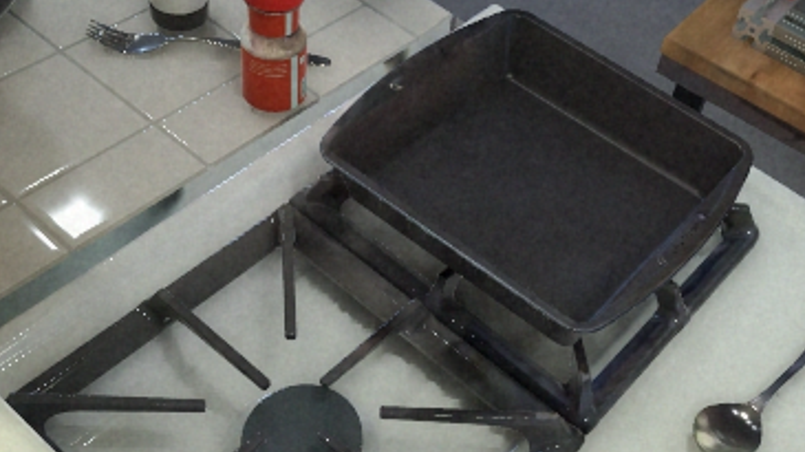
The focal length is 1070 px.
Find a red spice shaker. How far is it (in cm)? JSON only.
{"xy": [285, 76], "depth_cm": 76.6}
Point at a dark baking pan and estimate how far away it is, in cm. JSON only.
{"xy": [510, 115], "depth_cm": 78.9}
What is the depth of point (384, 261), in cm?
70.8
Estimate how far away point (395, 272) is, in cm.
70.3
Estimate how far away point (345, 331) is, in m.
0.708
